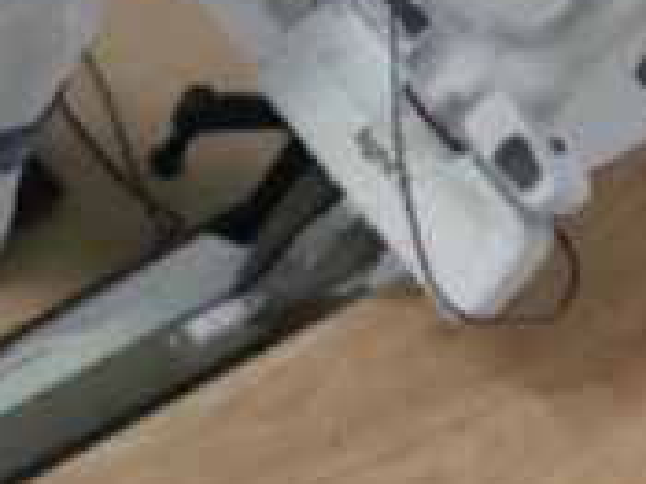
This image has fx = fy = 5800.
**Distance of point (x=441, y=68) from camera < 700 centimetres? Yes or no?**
yes

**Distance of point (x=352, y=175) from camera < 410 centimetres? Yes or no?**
yes

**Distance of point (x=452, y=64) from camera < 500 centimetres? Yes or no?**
yes

